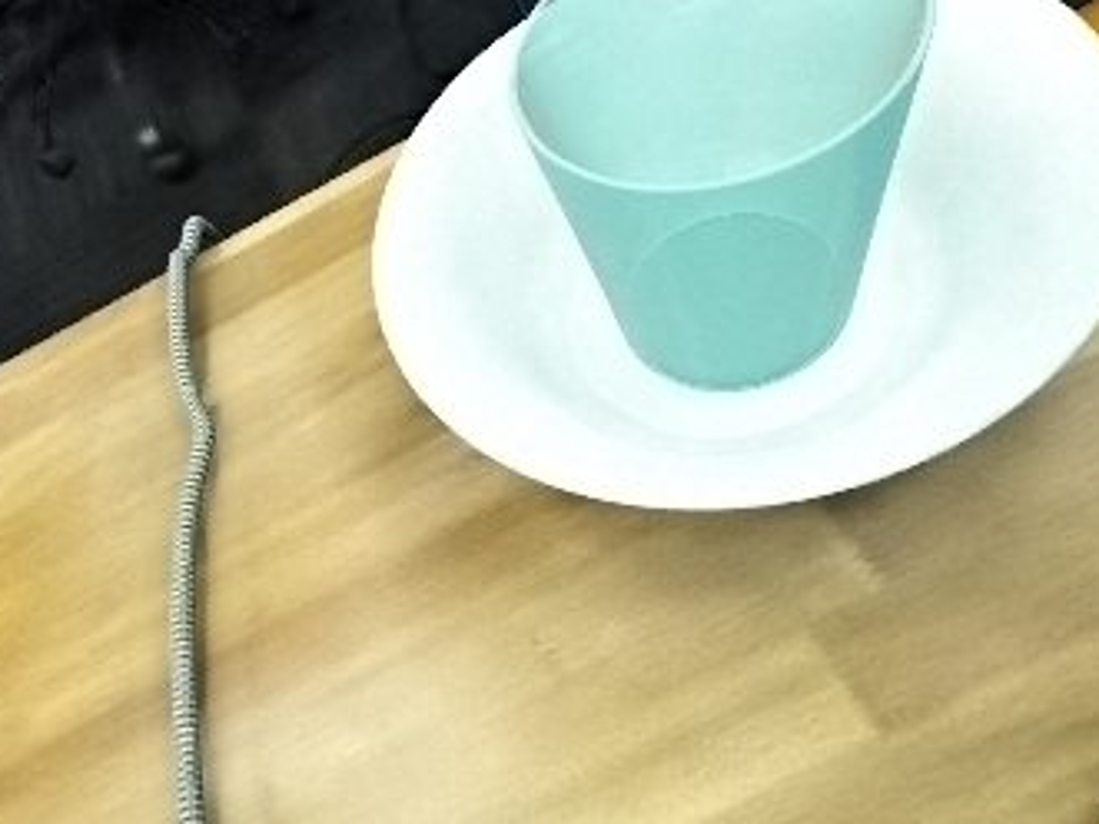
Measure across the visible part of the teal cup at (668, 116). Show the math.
True size ≈ 7.6 cm
Opposite edges: (508, 70), (889, 181)
Apparent size = √((889 - 508)² + (181 - 70)²) = 397 px
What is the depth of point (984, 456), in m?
0.217
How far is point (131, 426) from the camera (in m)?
0.307
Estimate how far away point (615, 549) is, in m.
0.235
